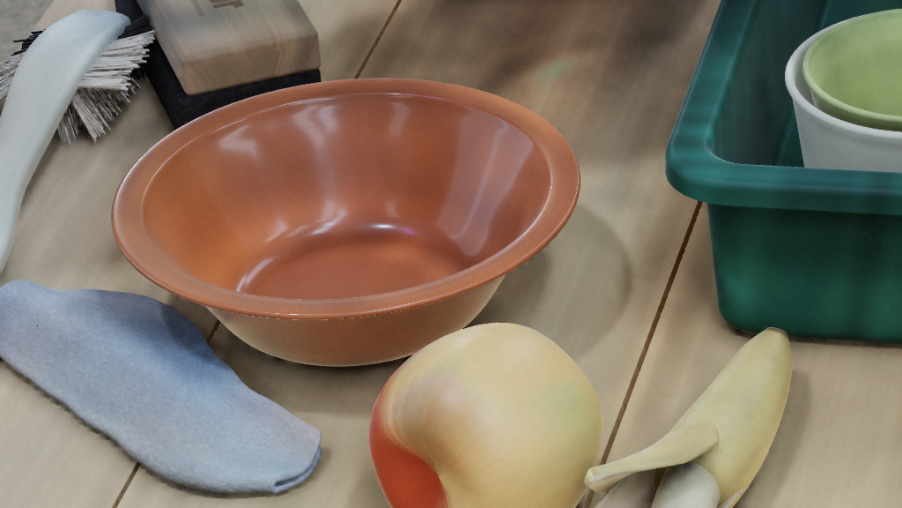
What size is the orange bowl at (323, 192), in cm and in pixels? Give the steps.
Real size ~ 15.9 cm
Edge pixels: (110, 221), (567, 221)
Apparent size = 567 - 110 = 457 px
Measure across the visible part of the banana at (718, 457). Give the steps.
Real size ~ 3.1 cm
Edge pixels: (684, 413), (745, 490)
Apparent size = sqrt((745 - 684)**2 + (490 - 413)**2) = 98 px
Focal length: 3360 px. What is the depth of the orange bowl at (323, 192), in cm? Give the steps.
Depth = focal length * real size / apparent size = 3360 * 15.9 / 457 = 116.9 cm
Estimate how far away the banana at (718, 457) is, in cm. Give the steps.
Depth = focal length * real size / apparent size = 3360 * 3.1 / 98 = 106.3 cm
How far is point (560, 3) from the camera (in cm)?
138.5
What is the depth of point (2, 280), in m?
1.228
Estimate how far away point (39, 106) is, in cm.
128.0
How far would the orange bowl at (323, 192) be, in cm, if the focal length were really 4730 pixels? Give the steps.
Depth = focal length * real size / apparent size = 4730 * 15.9 / 457 = 164.6 cm
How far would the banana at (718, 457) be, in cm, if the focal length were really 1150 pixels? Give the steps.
Depth = focal length * real size / apparent size = 1150 * 3.1 / 98 = 36.4 cm
